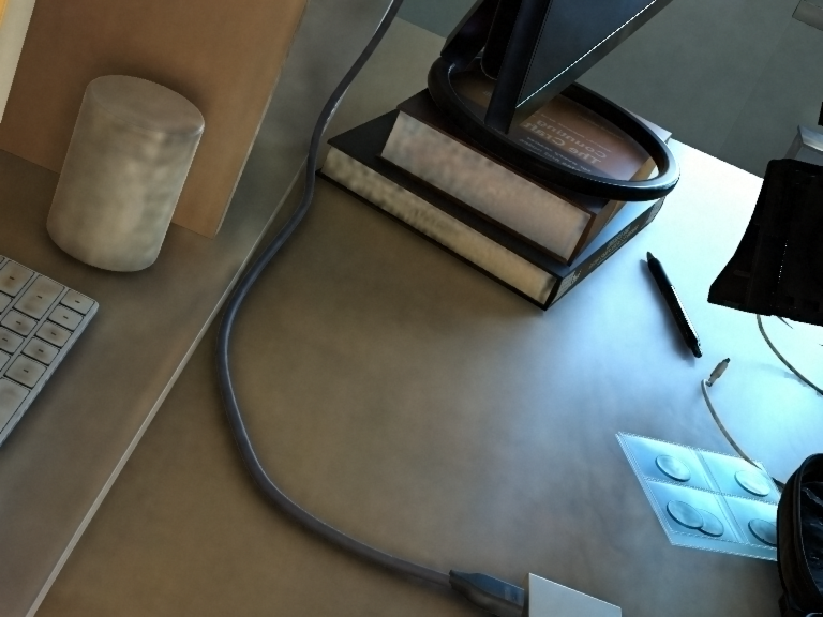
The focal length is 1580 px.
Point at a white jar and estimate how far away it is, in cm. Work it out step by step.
Pixel: (150, 149)
Edges: (92, 265), (153, 82)
Size in the image = sqrt((153 - 92)^2 + (265 - 82)^2) = 193 px
Actual size: about 10.7 cm
Depth = focal length * actual size / size in the image = 1580 * 10.7 / 193 = 87.6 cm
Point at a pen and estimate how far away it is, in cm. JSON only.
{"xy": [656, 272], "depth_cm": 120.3}
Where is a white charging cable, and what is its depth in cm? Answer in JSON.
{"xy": [717, 371], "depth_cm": 109.2}
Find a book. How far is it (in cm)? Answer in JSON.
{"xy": [490, 241], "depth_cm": 108.9}
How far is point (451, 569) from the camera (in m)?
0.799
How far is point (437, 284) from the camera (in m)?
1.058
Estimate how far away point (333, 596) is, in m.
0.745
